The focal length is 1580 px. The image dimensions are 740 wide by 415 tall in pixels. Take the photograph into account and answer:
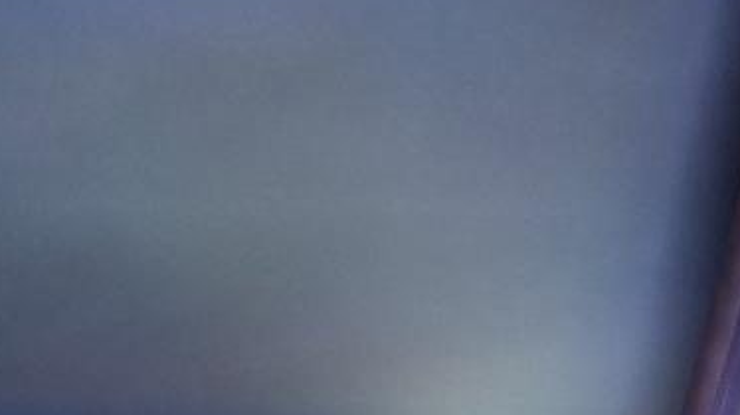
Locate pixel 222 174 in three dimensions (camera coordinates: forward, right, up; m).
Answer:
(0.073, -0.007, 0.002)

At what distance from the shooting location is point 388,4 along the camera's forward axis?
0.067 m

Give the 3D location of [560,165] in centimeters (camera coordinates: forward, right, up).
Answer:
(7.3, 0.9, 0.2)

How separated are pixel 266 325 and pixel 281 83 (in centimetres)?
1.5

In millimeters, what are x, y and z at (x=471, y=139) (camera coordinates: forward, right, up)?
(72, 5, 3)

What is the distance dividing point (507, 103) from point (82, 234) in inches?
0.83

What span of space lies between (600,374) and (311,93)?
0.94 inches

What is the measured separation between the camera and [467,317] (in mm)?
80

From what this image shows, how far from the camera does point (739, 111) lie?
7.2 centimetres

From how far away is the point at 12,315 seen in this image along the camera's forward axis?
0.078 meters

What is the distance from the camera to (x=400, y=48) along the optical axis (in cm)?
6.8

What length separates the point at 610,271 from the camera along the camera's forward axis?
0.078m

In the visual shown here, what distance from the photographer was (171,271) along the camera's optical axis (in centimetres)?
7.7

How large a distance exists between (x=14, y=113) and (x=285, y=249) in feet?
0.048

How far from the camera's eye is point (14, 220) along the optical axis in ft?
0.243

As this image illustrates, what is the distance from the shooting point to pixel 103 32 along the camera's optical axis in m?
0.067
